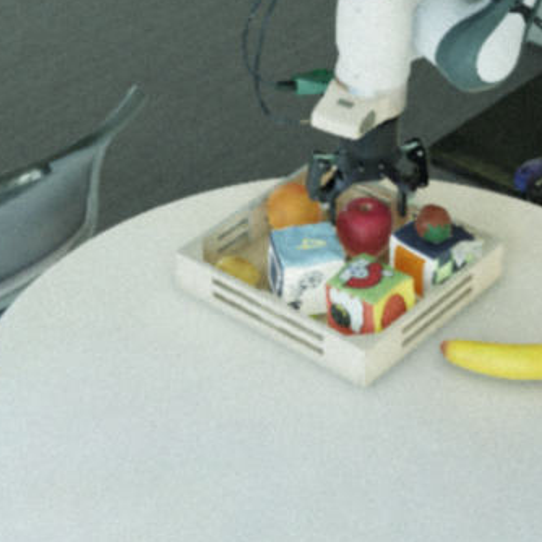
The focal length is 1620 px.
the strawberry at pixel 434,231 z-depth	1.95 metres
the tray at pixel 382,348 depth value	1.88 metres
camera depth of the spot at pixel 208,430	1.83 metres
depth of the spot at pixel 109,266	2.08 metres
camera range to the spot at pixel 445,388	1.89 metres
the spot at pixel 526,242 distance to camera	2.11 metres
